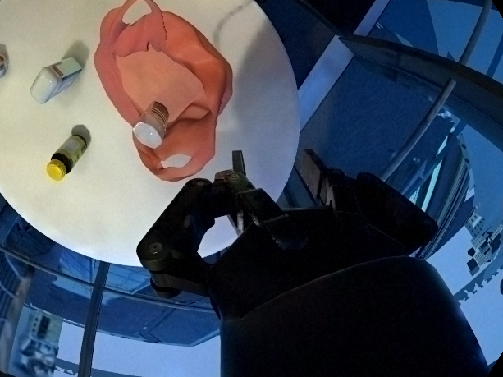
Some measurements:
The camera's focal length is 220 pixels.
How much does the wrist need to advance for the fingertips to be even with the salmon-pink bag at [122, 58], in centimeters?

23.2 centimeters

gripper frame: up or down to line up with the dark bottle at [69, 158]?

down

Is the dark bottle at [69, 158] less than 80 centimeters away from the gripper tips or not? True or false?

true

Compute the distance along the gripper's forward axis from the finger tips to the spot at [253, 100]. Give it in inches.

10.3 inches

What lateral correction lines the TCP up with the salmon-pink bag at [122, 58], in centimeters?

21.2 centimeters left

